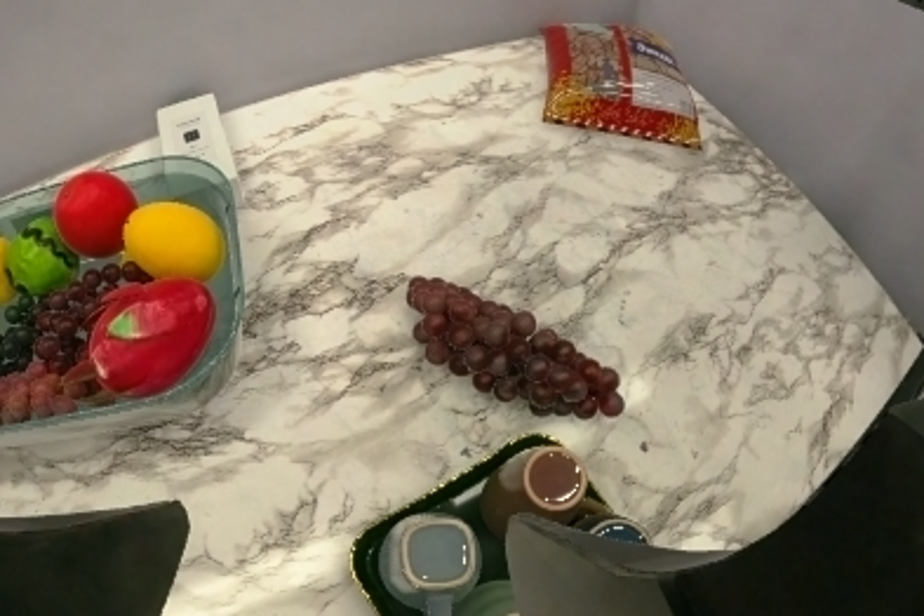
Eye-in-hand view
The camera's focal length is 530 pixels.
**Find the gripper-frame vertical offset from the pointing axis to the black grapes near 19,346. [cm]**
12.7 cm down

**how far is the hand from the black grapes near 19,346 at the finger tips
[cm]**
Approx. 42.7 cm

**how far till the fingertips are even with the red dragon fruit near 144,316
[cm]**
Approx. 22.1 cm

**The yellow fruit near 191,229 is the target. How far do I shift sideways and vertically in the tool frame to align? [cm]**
15.0 cm left, 3.7 cm down

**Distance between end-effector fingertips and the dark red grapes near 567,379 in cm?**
Approx. 30.1 cm

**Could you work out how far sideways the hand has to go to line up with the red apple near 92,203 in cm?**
24.2 cm left

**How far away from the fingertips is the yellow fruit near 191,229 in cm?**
Approx. 33.4 cm

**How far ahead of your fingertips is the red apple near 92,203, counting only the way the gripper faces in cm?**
Approx. 30.0 cm

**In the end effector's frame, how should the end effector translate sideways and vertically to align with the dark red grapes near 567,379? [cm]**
14.3 cm right, 13.3 cm down

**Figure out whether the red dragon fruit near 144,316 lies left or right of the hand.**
Left

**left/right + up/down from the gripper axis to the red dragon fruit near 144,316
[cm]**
16.6 cm left, 7.5 cm down

